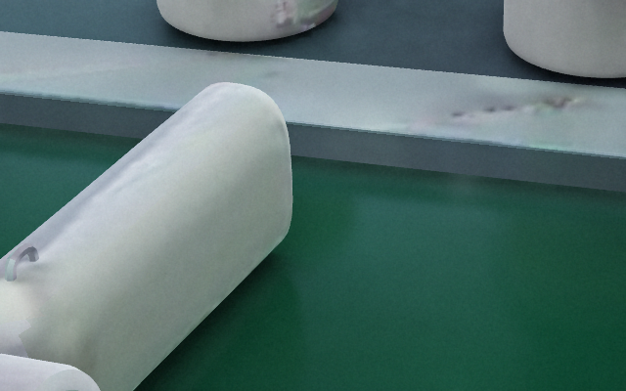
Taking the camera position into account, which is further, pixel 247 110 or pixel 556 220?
pixel 556 220

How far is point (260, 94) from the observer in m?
0.409

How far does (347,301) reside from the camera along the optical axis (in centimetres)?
41.0

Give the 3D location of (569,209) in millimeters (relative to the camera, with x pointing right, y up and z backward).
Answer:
(65, -4, -440)

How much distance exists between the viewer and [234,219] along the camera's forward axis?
393 millimetres

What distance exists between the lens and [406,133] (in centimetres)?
45.8

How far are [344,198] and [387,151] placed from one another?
0.067 feet

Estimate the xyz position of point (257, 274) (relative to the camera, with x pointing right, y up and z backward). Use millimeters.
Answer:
(-13, -19, -423)

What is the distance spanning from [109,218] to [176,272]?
0.072 ft

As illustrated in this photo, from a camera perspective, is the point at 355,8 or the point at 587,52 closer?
the point at 587,52

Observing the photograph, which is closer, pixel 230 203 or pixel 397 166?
pixel 230 203

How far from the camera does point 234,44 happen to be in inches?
20.12

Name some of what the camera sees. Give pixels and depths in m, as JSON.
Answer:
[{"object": "white fan", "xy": [83, 318], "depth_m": 0.342}]

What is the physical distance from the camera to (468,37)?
506 mm

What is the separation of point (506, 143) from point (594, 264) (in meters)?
0.048

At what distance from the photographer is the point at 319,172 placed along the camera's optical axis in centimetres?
46.4

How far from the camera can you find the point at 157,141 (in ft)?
1.271

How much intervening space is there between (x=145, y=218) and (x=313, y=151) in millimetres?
113
